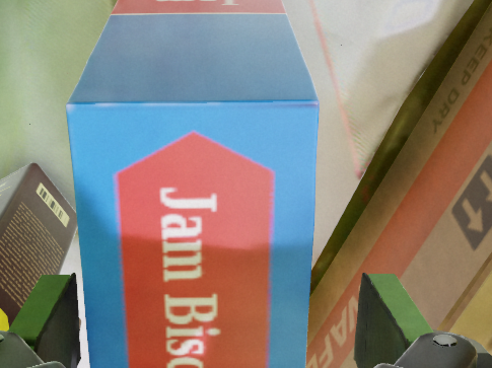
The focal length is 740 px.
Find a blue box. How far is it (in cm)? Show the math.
Pixel: (181, 120)
Edges: (71, 154), (316, 154)
Size in pixels = 316 − 71 = 245 px
True size ≈ 5.0 cm
Distance = focal length × true size ÷ size in pixels = 740 × 5.0 ÷ 245 = 15.1 cm
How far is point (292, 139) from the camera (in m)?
0.15
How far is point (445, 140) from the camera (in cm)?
34.6
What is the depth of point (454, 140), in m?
0.34
